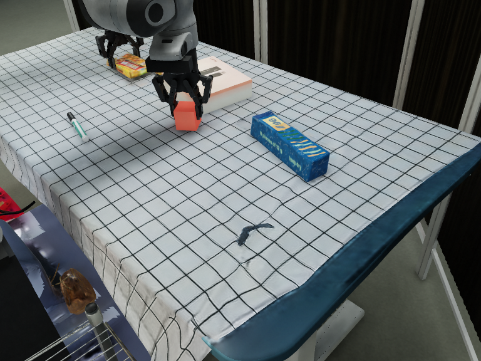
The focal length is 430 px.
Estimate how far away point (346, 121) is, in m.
0.973
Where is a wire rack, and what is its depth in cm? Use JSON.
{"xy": [96, 326], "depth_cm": 79.0}
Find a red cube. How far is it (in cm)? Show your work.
Position in the image: (181, 113)
Edges: (187, 101), (187, 130)
Size in the image = 130 - 101 = 29 px
Physical size ~ 6.7 cm
Depth = focal length * physical size / size in the image = 430 * 6.7 / 29 = 99.3 cm
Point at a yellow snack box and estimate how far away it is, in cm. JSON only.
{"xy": [132, 63], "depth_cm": 126.0}
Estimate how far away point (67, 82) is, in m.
1.266
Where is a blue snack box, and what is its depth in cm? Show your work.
Position in the image: (296, 148)
Edges: (278, 158), (300, 131)
Size in the image = sqrt((300 - 278)**2 + (158 - 131)**2) = 35 px
Physical size ~ 6.9 cm
Depth = focal length * physical size / size in the image = 430 * 6.9 / 35 = 84.8 cm
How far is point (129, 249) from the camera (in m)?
0.716
